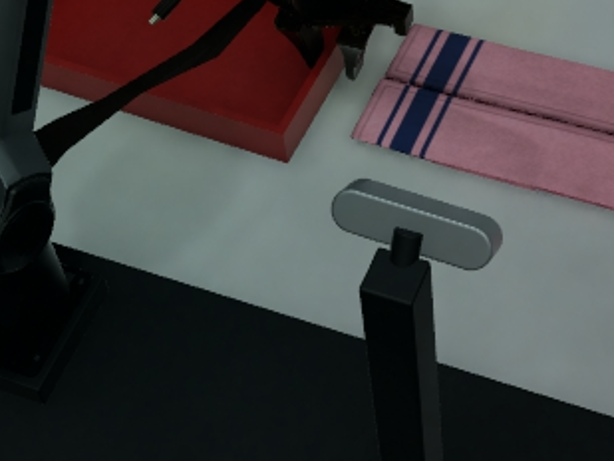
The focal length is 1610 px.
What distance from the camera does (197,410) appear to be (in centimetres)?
115.3

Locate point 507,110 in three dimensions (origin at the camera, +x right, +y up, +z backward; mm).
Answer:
(169, 102, -1375)

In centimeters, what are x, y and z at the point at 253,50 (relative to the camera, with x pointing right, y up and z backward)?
(-4.8, 16.2, -144.9)

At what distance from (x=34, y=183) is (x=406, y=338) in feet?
1.022

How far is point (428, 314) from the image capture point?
884 mm

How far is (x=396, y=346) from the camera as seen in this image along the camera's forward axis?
0.882 m

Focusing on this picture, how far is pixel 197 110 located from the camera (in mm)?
1370

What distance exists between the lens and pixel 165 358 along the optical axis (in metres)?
1.180

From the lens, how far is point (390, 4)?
1.325 meters

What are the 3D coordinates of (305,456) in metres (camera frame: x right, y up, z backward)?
(-0.002, -0.155, -1.124)

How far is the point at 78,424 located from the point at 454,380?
0.268 meters

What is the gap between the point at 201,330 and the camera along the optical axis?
1192 mm

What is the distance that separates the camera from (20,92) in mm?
1045

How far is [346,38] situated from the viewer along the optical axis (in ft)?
4.367

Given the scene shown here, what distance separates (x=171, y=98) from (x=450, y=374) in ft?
1.243

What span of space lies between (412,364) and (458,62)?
0.569 m
